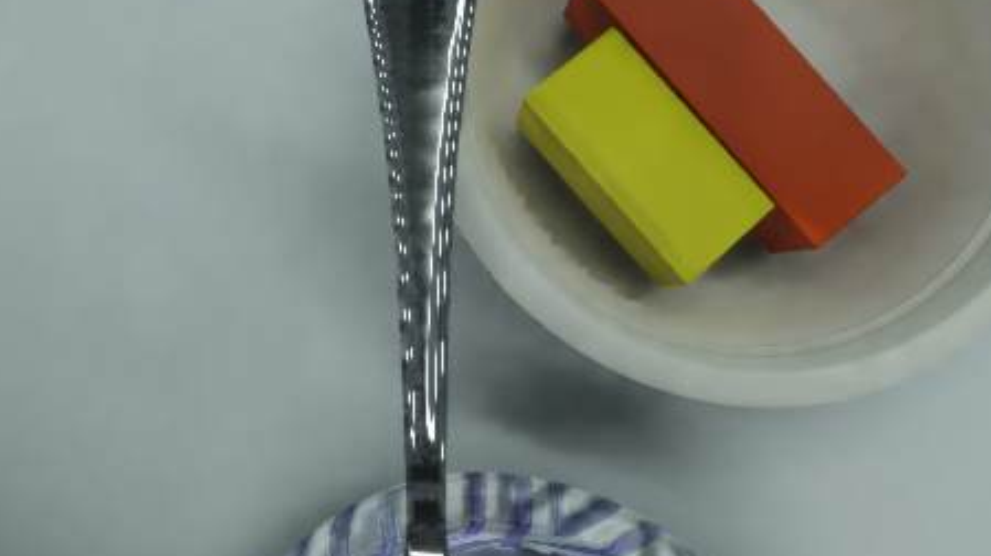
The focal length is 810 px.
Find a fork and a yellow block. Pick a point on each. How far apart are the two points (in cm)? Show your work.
Fork: pixel (433, 12), depth ≈ 15.0 cm
Yellow block: pixel (641, 144), depth ≈ 19.7 cm
Offset in the image plane ≈ 5.4 cm
Depth offset = 19.7 − 15.0 = 4.7 cm
Total distance = √(offset in the image plane² + depth offset²) = √(5.4² + 4.7²) = 7.2 cm
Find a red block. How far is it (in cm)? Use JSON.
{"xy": [705, 38], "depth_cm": 19.9}
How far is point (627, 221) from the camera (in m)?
0.195
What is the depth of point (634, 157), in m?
0.196
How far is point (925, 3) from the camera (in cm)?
20.9
